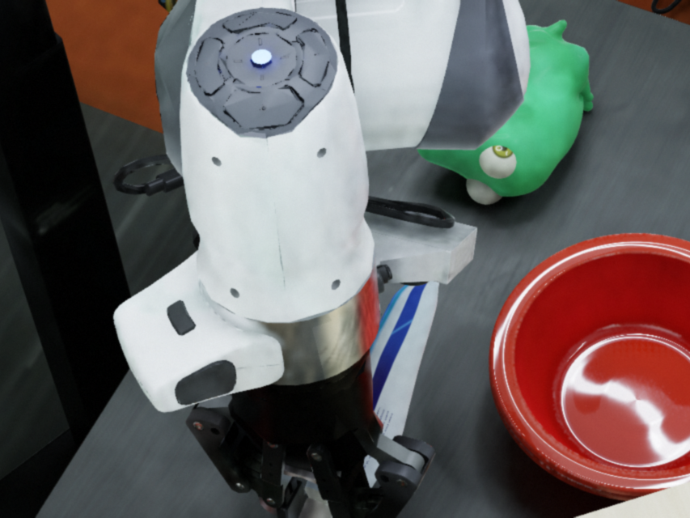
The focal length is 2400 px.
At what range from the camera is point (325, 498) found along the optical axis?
4.218 ft

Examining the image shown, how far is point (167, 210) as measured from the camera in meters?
2.427

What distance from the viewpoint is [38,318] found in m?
1.983

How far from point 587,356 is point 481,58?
33.4cm

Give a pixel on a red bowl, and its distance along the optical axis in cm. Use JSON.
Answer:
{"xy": [615, 495], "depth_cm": 134.5}

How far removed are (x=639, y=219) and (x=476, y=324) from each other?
0.422ft

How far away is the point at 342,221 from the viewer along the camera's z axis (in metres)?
1.127

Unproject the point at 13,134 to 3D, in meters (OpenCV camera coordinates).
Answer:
(-0.243, -0.091, 1.760)

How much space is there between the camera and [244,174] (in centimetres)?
109.2

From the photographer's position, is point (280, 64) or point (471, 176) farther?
point (471, 176)

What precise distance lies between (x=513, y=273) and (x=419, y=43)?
35.5cm

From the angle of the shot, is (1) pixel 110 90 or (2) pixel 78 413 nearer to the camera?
(2) pixel 78 413

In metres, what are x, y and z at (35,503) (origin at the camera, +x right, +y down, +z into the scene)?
(-0.273, 0.215, 2.124)

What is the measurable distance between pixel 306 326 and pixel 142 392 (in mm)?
320

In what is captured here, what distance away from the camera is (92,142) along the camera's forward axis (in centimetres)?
248.1

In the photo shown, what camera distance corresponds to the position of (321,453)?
125.9 cm

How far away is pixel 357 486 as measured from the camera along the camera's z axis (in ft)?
4.309

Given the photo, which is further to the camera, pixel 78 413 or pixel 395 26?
pixel 78 413
